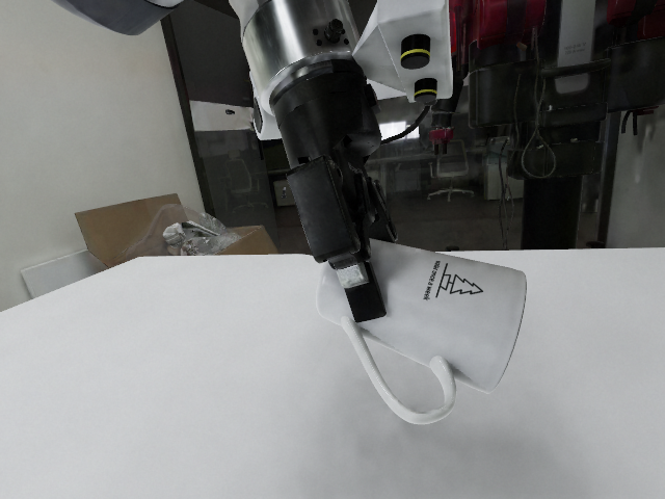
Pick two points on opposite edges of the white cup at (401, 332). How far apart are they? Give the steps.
Actual span ≈ 12.4 cm
Opposite edges: (322, 316), (511, 356)
Span in pixels = √((511 - 322)² + (356 - 316)²) = 193 px
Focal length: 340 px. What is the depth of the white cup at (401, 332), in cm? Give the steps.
Distance = focal length · actual span / span in pixels = 340 · 12.4 / 193 = 21.8 cm
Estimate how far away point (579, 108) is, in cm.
114.4
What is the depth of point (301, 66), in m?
0.22
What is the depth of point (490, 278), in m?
0.21
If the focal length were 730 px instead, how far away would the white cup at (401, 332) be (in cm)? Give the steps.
Distance = focal length · actual span / span in pixels = 730 · 12.4 / 193 = 46.9 cm
